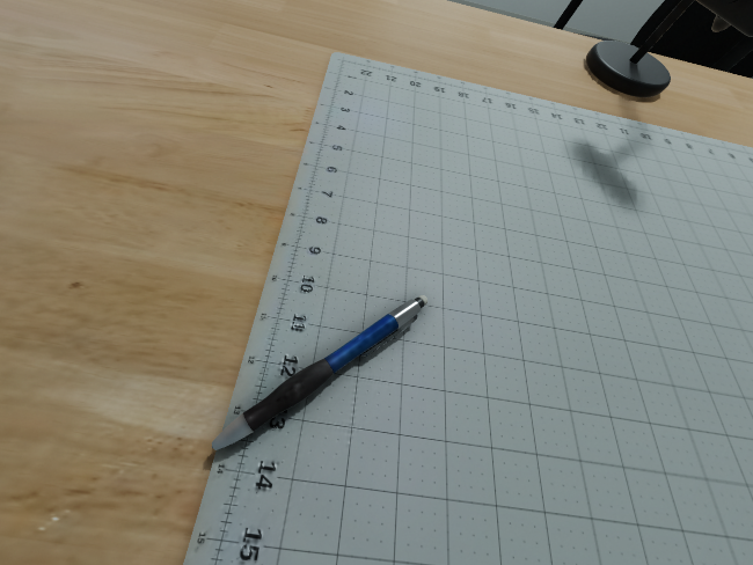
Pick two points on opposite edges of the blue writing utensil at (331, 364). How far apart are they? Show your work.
Physical size ≈ 13.4 cm
Opposite edges: (212, 444), (427, 301)
Size in pixels = √((427 − 212)² + (444 − 301)²) = 258 px
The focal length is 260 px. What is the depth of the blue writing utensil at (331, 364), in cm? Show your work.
Depth = focal length × physical size / size in pixels = 260 × 13.4 / 258 = 13.5 cm
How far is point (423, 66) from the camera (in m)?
0.286
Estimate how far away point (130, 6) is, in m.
0.263
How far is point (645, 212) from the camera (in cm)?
23.2
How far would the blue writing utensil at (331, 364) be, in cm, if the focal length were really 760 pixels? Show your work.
Depth = focal length × physical size / size in pixels = 760 × 13.4 / 258 = 39.5 cm
